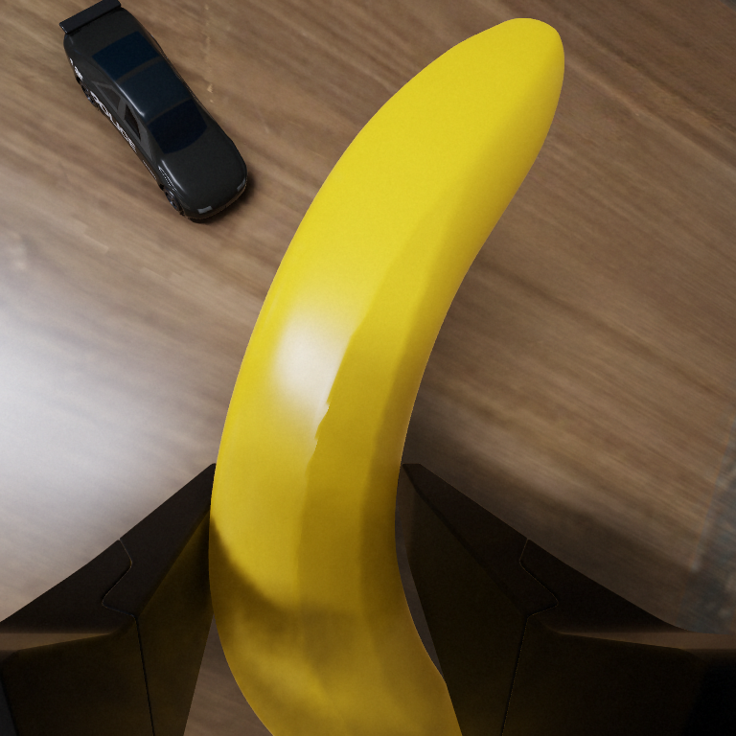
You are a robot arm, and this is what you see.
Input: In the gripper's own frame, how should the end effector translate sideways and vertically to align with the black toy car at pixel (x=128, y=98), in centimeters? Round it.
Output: left by 6 and up by 9
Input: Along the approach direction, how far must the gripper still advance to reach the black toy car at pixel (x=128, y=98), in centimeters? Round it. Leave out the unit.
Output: 8
